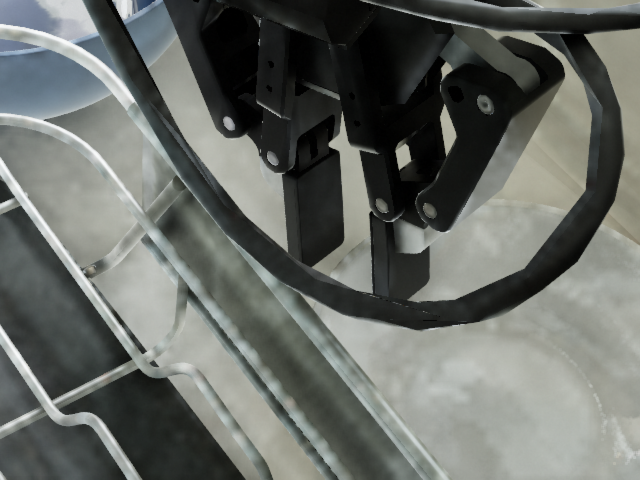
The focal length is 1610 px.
- the point at (x=516, y=322) range from camera (centimeters): 55.4
- depth to the point at (x=596, y=184) (centimeters): 29.6
- depth reading for the point at (x=328, y=79) (centimeters): 47.6
- the point at (x=195, y=145) distance from lens (centimeters): 59.9
- the point at (x=375, y=96) observed depth (centimeters): 46.0
- direct distance the point at (x=363, y=196)–the point at (x=12, y=314) (centimeters): 14.2
